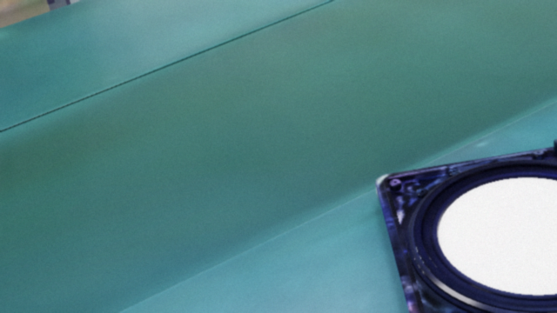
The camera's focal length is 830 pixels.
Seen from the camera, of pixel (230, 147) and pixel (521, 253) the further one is pixel (230, 147).
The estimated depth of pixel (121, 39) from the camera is 132.2 cm.
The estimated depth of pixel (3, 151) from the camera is 109.6 cm.
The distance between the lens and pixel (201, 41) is 126.9 cm.
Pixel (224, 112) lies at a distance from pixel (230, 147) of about 8.6 cm.
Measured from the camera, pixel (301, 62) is 116.8 cm away.
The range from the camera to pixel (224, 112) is 108.8 cm.
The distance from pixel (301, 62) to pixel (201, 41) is 18.7 cm.
